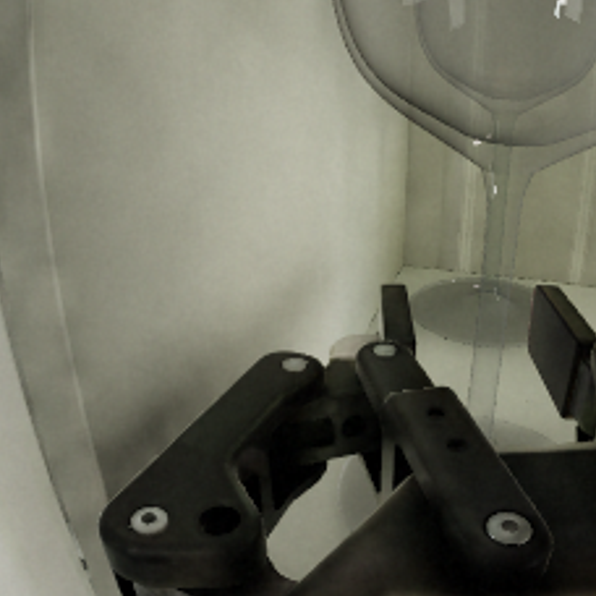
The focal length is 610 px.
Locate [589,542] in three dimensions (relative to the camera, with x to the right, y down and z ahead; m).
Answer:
(0.039, 0.034, 0.072)

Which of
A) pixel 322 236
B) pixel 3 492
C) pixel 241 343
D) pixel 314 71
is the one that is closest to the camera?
pixel 241 343

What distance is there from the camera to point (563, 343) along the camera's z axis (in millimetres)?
136

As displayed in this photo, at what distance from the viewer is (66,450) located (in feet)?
0.32

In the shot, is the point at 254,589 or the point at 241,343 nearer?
the point at 254,589

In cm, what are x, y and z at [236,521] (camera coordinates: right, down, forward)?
(-0.9, 3.1, 8.2)

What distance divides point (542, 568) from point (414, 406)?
0.117 ft

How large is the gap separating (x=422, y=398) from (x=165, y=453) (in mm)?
43

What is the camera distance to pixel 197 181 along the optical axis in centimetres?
12.0

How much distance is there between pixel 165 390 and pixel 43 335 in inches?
1.33

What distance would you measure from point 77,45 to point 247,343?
0.09 meters

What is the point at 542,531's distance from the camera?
0.07 m

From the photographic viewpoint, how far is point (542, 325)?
152 mm

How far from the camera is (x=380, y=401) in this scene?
0.347ft

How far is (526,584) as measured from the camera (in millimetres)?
65

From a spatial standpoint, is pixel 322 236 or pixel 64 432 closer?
pixel 64 432

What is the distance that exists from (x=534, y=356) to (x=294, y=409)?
0.08m

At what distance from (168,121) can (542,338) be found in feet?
0.36

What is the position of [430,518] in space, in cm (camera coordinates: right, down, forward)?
(1.8, 3.1, 8.1)

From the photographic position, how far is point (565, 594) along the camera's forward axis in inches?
2.55

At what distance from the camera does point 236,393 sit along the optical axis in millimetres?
109

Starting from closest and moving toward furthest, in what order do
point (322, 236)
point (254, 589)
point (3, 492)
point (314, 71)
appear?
point (254, 589), point (314, 71), point (322, 236), point (3, 492)
